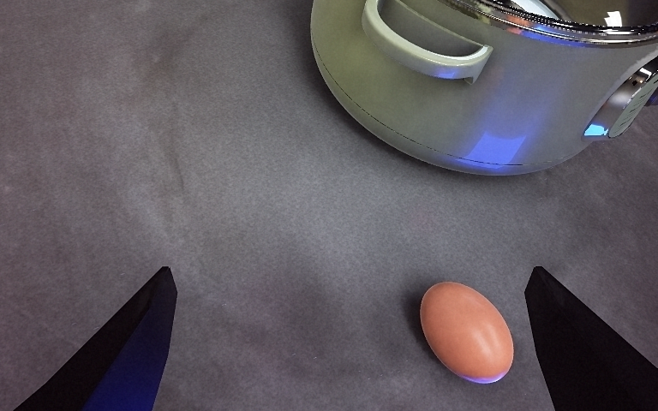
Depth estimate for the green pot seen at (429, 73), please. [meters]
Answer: 0.258 meters
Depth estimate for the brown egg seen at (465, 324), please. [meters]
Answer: 0.266 meters
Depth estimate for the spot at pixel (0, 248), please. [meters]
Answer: 0.290 meters
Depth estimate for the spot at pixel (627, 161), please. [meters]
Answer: 0.414 meters
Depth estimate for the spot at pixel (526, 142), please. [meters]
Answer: 0.322 meters
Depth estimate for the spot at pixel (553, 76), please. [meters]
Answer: 0.279 meters
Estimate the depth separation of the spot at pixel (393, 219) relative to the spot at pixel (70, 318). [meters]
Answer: 0.070 meters
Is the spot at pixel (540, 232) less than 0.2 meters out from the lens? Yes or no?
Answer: No
